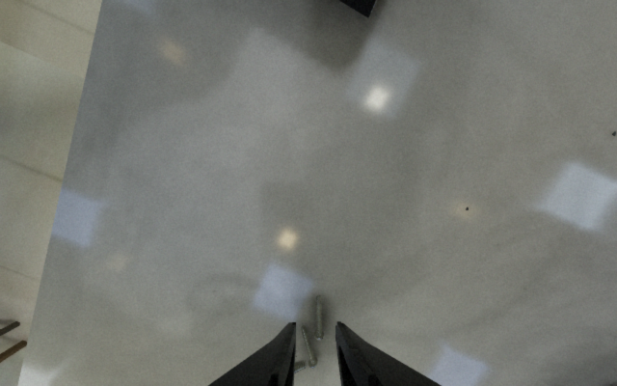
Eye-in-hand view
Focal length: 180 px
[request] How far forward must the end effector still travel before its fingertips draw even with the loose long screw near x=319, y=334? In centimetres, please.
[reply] Close to 1.6 centimeters.
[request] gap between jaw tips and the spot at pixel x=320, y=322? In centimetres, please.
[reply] I estimate 1.6 centimeters.
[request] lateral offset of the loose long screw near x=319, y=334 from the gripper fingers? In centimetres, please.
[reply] About 0.3 centimeters to the right.
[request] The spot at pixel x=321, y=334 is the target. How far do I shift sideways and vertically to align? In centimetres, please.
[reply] The move is 0.5 centimeters to the right and 1.5 centimeters down.
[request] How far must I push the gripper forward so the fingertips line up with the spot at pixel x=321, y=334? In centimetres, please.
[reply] Looks like 1.7 centimeters.
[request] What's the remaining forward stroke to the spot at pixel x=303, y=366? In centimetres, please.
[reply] 2.3 centimeters ahead.
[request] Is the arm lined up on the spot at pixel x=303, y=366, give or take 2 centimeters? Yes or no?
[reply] no
